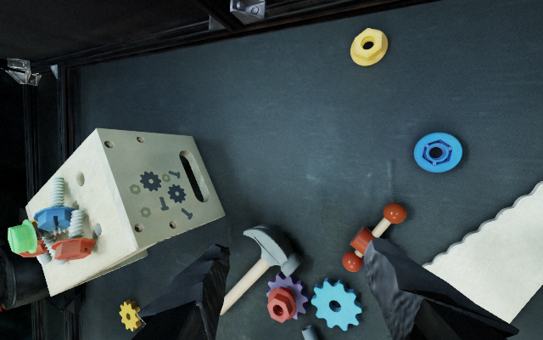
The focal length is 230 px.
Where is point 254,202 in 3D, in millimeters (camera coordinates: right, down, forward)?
(-23, 43, 300)

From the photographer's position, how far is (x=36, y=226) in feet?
0.80

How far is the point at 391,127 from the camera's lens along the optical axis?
0.23m

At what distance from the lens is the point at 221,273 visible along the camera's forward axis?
8.0cm

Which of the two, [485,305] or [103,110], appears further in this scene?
[103,110]

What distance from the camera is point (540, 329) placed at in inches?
7.35

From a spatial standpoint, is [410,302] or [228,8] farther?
[228,8]

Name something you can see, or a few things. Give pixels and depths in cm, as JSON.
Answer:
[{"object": "yellow nut", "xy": [364, 36], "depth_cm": 22.0}, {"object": "hammer", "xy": [278, 241], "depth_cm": 26.2}, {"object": "blue screw", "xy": [52, 213], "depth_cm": 22.7}, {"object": "wooden toy workbench", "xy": [113, 172], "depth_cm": 22.1}, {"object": "light blue gear", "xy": [325, 299], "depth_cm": 25.5}, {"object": "green screw", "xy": [25, 238], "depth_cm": 21.7}]

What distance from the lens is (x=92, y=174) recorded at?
0.768 feet

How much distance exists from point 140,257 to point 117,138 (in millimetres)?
241

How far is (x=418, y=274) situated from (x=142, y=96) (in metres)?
0.44

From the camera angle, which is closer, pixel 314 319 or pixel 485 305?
pixel 485 305

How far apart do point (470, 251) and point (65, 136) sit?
2.216ft

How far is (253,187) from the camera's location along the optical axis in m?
0.30

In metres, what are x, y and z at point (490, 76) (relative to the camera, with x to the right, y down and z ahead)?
(0.183, -0.077, 0.191)

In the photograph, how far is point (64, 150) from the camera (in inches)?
18.75

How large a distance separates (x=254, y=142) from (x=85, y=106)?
402 mm

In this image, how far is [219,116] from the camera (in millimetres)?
317
